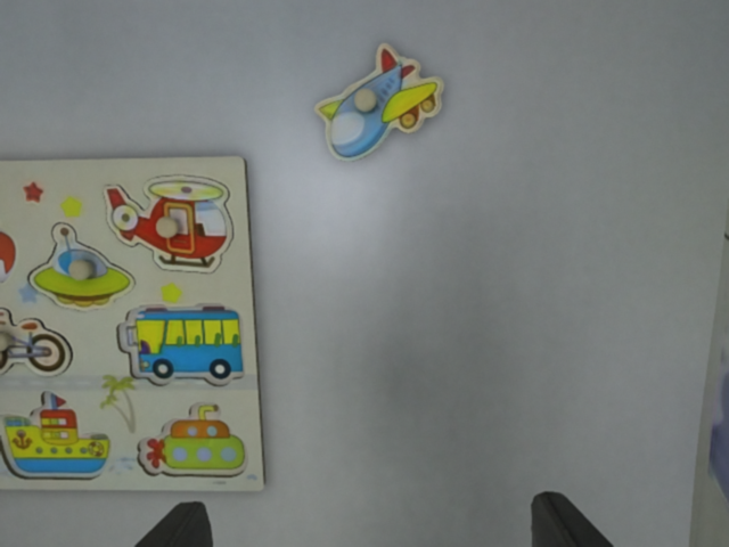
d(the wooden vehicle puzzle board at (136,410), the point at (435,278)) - 21.9 centimetres
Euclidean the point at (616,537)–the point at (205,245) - 33.9 centimetres
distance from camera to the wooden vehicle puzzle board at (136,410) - 32.0 centimetres
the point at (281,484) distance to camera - 33.0 centimetres
